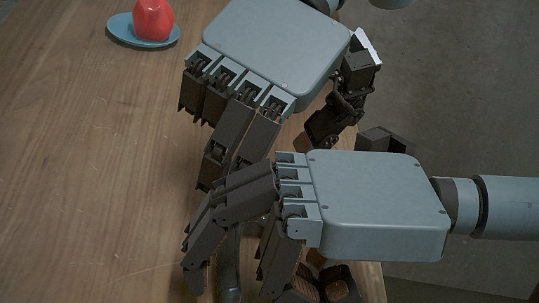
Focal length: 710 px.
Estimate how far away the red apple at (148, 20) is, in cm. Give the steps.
True span ~ 5.4 cm
Opposite edges: (132, 20), (173, 20)
Span in pixels = 173 - 132 = 41 px
Distance = focal length * true span / span in pixels = 710 * 5.4 / 41 = 93.5 cm
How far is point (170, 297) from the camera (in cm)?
57.7
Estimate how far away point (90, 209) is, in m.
0.647
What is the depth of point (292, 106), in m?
0.581
